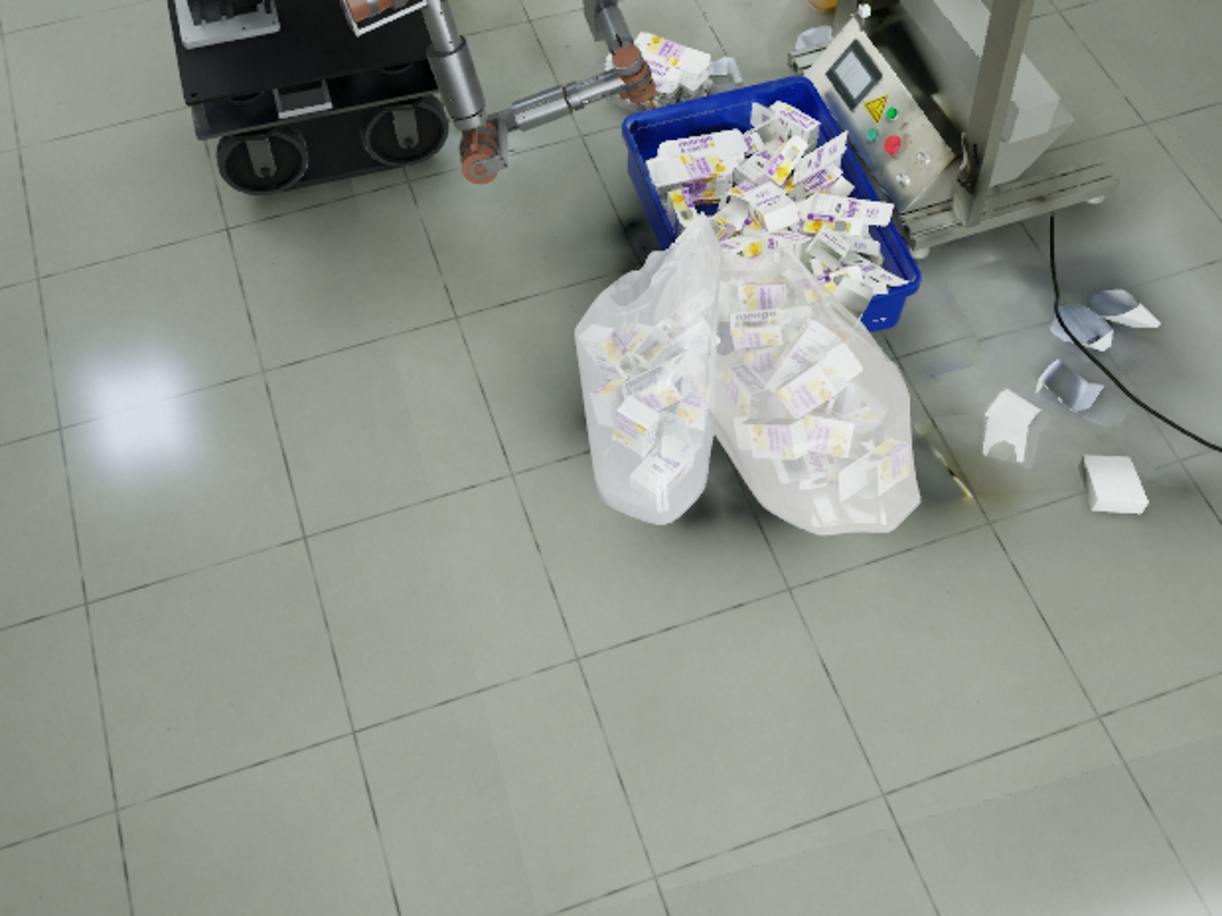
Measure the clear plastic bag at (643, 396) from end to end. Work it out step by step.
True size: about 49.3 cm
Edge pixels: (638, 518), (650, 253)
Size in pixels = sqrt((650 - 638)^2 + (518 - 253)^2) = 265 px
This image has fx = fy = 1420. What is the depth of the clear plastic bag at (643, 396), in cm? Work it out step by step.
Depth = focal length * true size / size in pixels = 1420 * 49.3 / 265 = 264.2 cm
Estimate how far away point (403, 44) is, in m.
2.770
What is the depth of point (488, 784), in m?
2.339
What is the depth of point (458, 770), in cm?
235.3
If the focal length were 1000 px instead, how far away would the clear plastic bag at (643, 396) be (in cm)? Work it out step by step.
Depth = focal length * true size / size in pixels = 1000 * 49.3 / 265 = 186.0 cm
